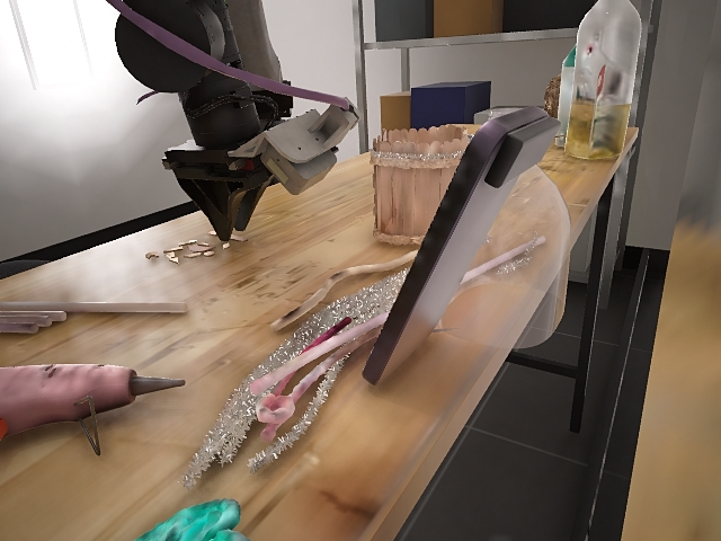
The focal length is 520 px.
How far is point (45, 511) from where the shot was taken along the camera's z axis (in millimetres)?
208

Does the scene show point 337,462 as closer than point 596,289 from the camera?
Yes

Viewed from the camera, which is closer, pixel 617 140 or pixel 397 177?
pixel 397 177

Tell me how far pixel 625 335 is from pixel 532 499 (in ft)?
2.16

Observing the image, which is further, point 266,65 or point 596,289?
point 596,289

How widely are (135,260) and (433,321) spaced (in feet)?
1.01

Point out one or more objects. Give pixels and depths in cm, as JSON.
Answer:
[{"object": "clear bottle", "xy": [596, 127], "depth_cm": 75.3}, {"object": "black phone", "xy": [496, 160], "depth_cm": 19.5}, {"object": "pink pipe cleaner", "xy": [350, 333], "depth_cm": 29.9}, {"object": "pink glue gun", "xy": [36, 408], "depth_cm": 24.5}, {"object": "long thin rod", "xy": [8, 306], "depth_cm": 38.1}]

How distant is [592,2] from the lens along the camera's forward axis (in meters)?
1.66

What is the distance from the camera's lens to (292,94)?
0.31m

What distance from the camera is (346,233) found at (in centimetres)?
51.3

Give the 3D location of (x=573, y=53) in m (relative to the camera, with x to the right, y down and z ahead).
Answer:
(0.345, -0.350, 0.833)

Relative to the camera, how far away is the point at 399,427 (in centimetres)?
24.3

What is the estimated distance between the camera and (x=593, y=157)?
0.77 meters

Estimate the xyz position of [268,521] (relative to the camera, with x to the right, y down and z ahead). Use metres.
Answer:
(-0.035, 0.096, 0.197)

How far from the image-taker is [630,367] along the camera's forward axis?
1.54m

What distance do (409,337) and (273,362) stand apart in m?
0.08

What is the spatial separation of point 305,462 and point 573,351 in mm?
1593

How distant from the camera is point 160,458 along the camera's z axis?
0.23 metres
